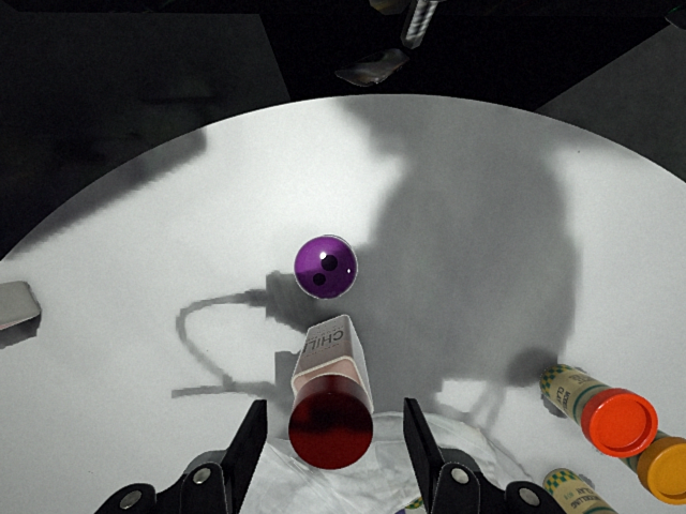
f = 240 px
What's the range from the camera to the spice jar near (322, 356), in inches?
6.3 inches.
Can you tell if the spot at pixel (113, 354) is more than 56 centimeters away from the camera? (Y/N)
N.
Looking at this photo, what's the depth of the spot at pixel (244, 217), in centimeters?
21.8 centimeters.
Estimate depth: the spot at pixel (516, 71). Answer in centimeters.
38.6 centimeters.
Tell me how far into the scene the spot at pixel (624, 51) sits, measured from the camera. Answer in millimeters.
345 millimeters.
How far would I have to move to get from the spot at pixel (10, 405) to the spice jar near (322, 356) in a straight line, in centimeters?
32.0 centimeters.
